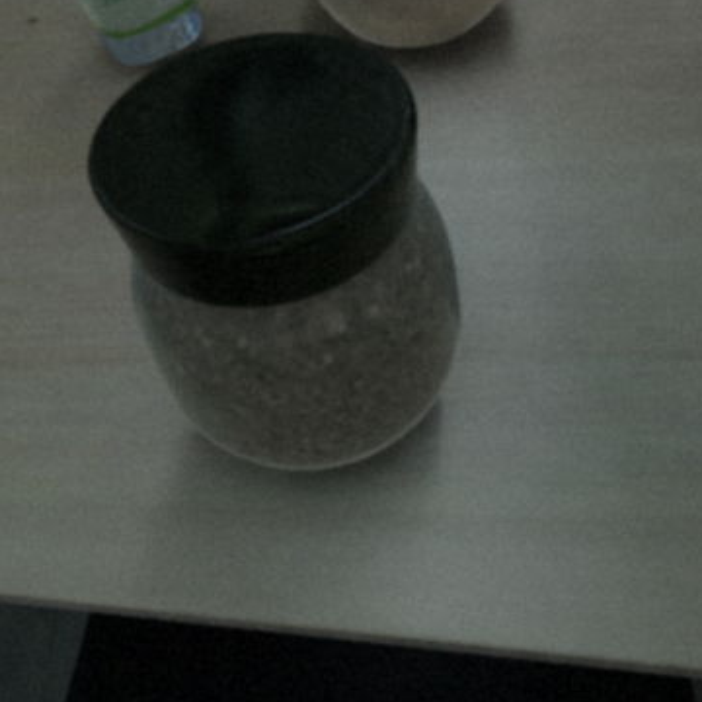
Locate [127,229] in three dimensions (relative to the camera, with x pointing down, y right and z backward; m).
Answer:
(-0.022, -0.039, -0.096)

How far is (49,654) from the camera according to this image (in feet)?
2.724

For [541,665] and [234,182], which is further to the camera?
[541,665]

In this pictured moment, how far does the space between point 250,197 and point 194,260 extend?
0.048 feet

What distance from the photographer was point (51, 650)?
2.732 ft

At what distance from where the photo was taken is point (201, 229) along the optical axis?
9.3 centimetres

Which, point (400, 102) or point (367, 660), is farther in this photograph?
point (367, 660)

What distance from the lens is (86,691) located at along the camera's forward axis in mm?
609

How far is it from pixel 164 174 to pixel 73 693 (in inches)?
27.04

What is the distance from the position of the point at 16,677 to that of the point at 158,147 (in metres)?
0.970

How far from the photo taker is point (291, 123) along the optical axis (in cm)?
10.6

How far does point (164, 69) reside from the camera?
4.70 inches

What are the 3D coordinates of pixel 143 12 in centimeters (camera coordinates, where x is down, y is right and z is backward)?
(-17.7, -10.8, -28.1)

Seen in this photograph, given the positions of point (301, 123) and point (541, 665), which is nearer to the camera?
point (301, 123)

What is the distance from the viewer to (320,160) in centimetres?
9.9

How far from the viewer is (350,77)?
112 millimetres

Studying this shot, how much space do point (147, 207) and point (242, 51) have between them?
49 millimetres

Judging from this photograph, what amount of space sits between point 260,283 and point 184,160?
1.10 inches

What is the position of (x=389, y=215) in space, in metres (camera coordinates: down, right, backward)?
(-0.025, 0.007, -0.103)

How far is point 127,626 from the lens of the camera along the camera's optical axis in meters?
0.637

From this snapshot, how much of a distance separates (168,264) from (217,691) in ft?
2.048
